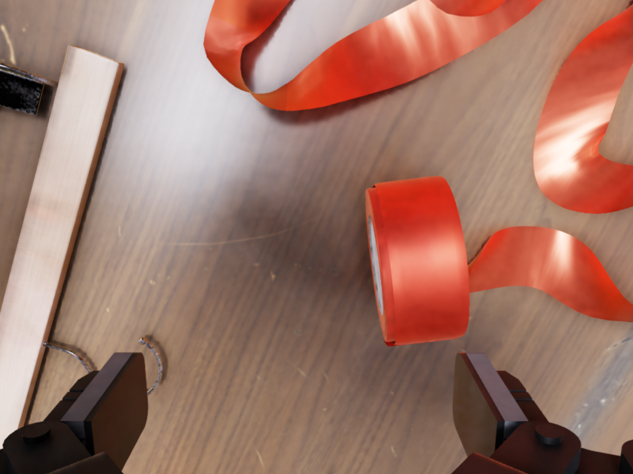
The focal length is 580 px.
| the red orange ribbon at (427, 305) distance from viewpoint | 26.9 centimetres |
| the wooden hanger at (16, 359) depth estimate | 35.2 centimetres |
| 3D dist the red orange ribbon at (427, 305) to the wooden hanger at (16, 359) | 25.2 centimetres |
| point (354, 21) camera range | 31.9 centimetres |
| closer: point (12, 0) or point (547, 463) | point (547, 463) |
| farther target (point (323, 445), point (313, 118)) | point (323, 445) |
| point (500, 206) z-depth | 34.4 centimetres |
